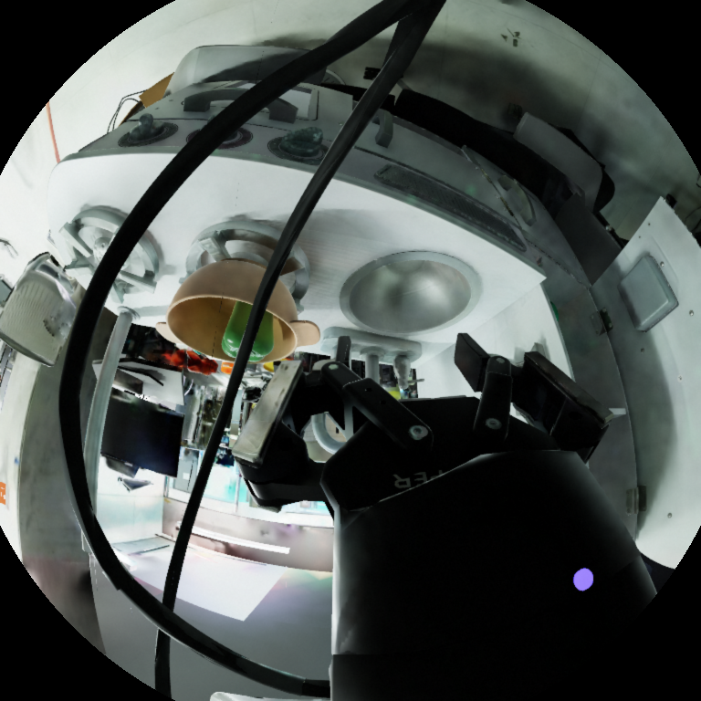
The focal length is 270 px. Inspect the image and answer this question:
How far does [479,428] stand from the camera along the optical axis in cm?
7.6

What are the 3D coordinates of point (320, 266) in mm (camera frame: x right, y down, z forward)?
(-29, -83, 254)

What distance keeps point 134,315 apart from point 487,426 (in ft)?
1.47

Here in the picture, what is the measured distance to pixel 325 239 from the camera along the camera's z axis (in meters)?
0.22

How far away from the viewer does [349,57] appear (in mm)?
504

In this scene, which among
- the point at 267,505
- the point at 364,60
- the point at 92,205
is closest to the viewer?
the point at 267,505

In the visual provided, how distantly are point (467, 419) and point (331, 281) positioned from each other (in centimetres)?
22.0

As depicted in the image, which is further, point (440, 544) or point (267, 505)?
point (267, 505)

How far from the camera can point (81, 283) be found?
23.6 cm

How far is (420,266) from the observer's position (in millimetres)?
341

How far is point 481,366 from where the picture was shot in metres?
0.13

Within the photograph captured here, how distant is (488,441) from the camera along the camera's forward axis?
73 mm

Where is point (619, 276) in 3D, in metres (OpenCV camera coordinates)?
(0.461, -0.128, 0.285)

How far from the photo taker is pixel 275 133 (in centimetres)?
18.4

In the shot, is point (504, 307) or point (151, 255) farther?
point (504, 307)

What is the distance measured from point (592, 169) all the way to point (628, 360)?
1.143 ft

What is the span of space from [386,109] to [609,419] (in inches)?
25.39
